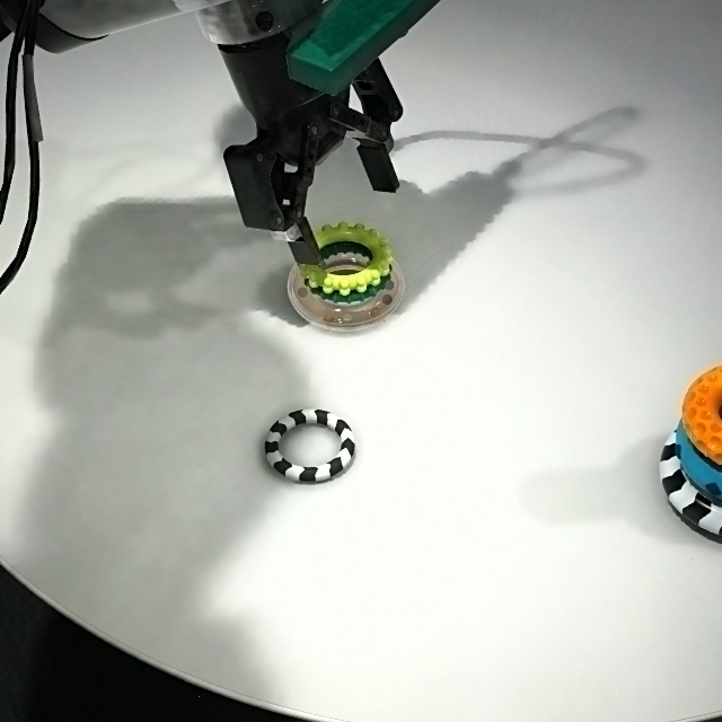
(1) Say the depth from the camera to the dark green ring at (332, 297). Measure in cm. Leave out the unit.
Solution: 128.5
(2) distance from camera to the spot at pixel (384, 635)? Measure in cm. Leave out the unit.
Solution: 112.6
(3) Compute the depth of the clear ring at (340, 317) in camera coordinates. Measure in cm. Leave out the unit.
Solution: 128.7
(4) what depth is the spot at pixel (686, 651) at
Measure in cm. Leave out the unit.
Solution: 111.4
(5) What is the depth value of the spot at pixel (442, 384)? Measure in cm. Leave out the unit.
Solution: 126.8
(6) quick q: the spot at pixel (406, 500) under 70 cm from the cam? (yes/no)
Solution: No
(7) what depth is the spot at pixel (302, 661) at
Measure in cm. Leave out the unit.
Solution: 111.4
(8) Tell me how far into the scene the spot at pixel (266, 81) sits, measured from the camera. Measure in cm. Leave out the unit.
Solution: 119.0
